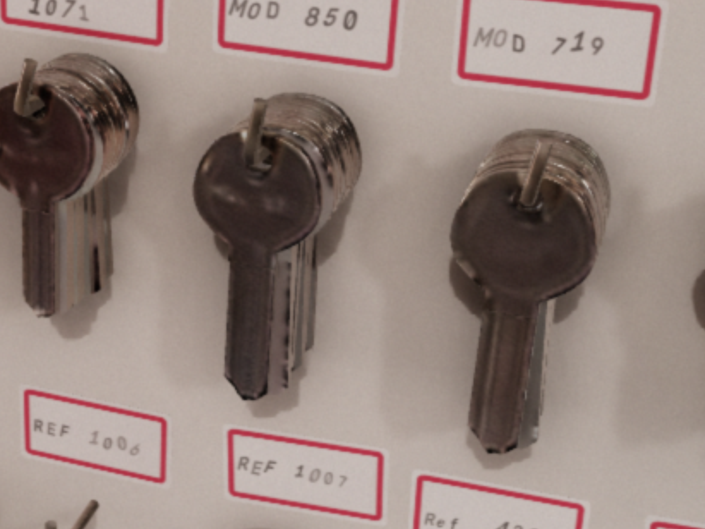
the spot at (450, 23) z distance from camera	28.1 cm
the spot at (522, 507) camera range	31.6 cm
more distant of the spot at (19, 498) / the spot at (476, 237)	the spot at (19, 498)
